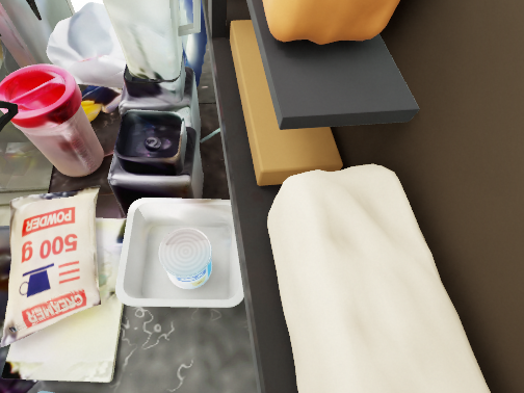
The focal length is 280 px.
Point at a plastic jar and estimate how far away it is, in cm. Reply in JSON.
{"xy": [68, 143], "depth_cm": 68.3}
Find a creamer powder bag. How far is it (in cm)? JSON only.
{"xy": [43, 232], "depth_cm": 41.7}
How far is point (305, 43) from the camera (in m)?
0.212
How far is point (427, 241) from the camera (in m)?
0.192
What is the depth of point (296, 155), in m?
0.280
